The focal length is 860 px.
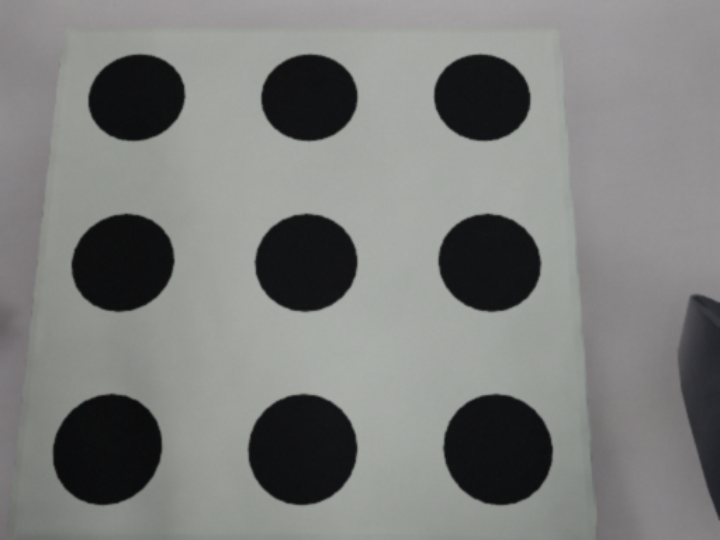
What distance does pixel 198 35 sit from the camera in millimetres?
97

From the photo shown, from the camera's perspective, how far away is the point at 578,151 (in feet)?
0.512

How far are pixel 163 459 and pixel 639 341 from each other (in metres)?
0.092

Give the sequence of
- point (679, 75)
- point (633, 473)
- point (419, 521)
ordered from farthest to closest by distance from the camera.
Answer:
point (679, 75) → point (633, 473) → point (419, 521)

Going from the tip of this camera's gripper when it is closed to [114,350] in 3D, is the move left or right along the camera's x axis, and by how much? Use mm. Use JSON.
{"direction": "left", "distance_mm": 20}

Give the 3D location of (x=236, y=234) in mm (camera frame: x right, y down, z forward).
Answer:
(-13, -4, 90)

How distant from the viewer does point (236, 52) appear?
0.096 metres

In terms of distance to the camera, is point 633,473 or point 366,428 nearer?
point 366,428

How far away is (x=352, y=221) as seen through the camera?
0.297 ft

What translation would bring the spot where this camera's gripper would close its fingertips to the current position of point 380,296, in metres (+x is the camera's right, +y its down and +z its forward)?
(0.007, -0.007, -0.016)

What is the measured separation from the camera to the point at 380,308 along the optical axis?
0.088 meters

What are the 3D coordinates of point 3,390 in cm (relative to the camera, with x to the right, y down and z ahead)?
(-6.0, 2.0, 14.4)

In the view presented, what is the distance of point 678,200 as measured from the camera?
0.153 meters

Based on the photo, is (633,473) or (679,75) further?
(679,75)

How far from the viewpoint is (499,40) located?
0.318 feet

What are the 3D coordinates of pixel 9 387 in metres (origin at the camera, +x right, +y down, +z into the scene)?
(-0.059, 0.020, 0.144)

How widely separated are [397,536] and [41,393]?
0.125ft

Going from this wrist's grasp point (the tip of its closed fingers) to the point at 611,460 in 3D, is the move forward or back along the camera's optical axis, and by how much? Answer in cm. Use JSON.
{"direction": "forward", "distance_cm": 3.6}

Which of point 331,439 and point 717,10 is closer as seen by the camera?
point 331,439

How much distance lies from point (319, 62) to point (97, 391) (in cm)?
4.3

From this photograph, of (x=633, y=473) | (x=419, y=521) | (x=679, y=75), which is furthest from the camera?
(x=679, y=75)

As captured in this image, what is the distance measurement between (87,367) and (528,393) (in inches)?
1.74

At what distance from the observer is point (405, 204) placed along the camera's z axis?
91mm

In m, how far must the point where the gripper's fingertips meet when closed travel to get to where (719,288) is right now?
0.081

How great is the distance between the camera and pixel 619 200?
0.153m

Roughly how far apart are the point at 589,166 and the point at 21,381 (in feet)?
0.349

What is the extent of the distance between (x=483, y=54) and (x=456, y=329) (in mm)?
32
